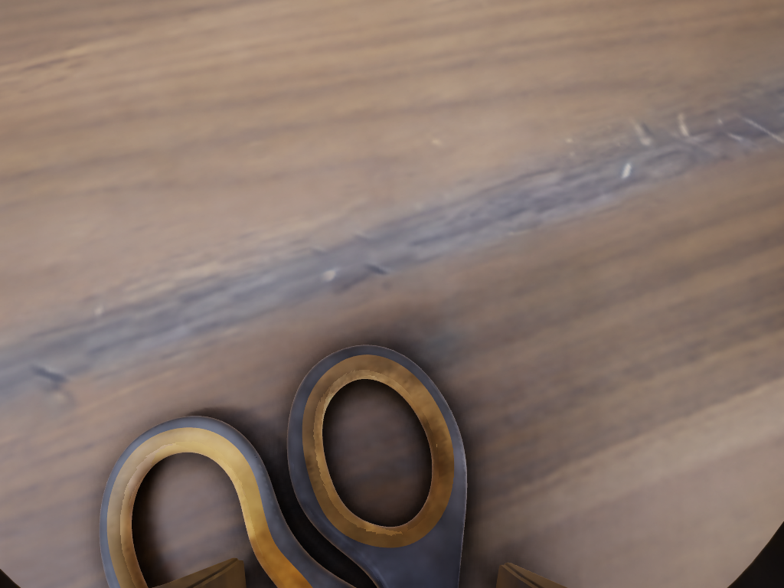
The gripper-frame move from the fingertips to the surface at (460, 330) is 23 mm to the right, 34 mm up and 51 mm forward.
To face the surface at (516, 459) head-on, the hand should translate 36 mm to the right and 12 mm up.
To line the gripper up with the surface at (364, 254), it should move 3 mm to the left and 50 mm up.
